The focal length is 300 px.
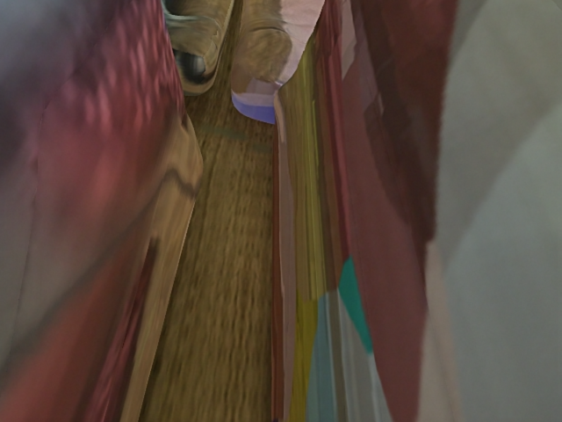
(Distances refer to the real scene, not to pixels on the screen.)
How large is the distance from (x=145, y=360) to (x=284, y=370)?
7.1cm

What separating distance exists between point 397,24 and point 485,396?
0.309 feet

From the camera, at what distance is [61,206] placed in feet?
0.220

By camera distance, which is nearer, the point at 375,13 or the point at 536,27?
the point at 536,27

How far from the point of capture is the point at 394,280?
0.229 feet

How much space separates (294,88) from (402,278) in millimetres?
168

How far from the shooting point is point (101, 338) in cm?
9.3

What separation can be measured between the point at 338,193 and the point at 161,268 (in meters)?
0.102

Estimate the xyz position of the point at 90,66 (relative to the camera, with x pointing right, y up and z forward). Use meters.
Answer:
(-0.048, 0.036, 0.075)

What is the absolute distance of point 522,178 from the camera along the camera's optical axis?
47 millimetres

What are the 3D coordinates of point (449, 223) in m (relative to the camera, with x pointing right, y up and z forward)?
(0.032, -0.002, 0.056)

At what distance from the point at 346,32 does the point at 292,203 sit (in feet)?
0.301

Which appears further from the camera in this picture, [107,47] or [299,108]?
[299,108]

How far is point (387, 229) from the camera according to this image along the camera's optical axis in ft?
0.247

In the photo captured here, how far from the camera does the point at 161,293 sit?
0.552 ft

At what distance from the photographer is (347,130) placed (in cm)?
10.8

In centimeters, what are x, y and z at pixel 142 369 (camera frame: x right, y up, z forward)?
(-6.9, -7.9, 14.8)

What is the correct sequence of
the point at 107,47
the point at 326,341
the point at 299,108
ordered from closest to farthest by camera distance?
the point at 107,47 < the point at 326,341 < the point at 299,108

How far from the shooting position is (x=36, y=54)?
5.9cm

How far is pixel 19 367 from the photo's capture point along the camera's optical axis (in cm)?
6.3

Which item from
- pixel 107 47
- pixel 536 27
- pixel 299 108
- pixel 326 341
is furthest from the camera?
pixel 299 108

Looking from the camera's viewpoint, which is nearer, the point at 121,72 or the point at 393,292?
the point at 393,292
